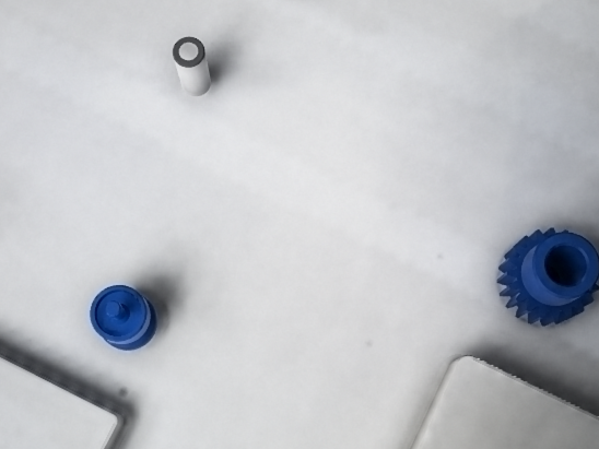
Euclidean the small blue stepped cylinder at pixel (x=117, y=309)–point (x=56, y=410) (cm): 3.0
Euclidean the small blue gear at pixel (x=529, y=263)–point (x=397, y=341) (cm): 3.7
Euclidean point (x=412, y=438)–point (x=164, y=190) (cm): 8.7
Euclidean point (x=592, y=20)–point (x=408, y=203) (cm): 6.9
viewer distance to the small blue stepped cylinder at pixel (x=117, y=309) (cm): 20.7
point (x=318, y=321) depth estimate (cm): 22.9
